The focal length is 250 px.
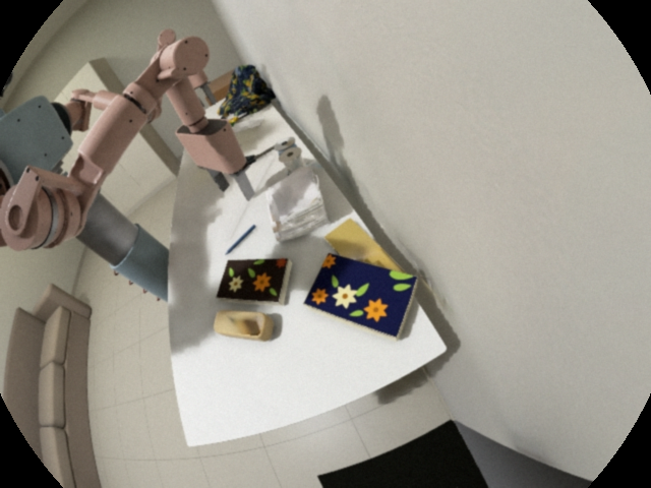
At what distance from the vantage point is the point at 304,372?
35.1 cm

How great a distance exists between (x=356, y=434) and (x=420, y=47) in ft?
3.842

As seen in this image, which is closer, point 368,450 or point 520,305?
point 520,305

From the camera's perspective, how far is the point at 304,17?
0.820ft

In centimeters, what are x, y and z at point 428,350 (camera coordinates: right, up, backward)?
(15.2, -15.6, -31.8)

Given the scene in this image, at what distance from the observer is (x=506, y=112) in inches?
3.97

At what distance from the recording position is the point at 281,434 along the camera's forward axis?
0.886 metres

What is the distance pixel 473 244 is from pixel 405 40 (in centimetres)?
19.2

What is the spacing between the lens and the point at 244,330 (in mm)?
381

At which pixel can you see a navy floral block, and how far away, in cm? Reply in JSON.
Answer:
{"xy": [361, 295], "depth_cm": 36.6}

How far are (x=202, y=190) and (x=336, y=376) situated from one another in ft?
2.302

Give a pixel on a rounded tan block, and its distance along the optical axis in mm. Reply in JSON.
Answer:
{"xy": [232, 323], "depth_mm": 395}

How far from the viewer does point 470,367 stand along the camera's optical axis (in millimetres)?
351

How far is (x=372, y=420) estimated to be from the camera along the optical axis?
0.837m

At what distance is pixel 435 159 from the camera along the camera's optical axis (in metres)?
0.203

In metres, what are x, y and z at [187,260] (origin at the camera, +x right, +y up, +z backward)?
(-0.360, -0.044, -0.575)

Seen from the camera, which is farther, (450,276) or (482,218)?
(450,276)

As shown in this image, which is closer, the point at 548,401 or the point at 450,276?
the point at 548,401

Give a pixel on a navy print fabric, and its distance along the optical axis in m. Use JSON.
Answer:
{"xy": [242, 90], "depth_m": 1.147}

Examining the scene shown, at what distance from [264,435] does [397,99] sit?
1.303 meters
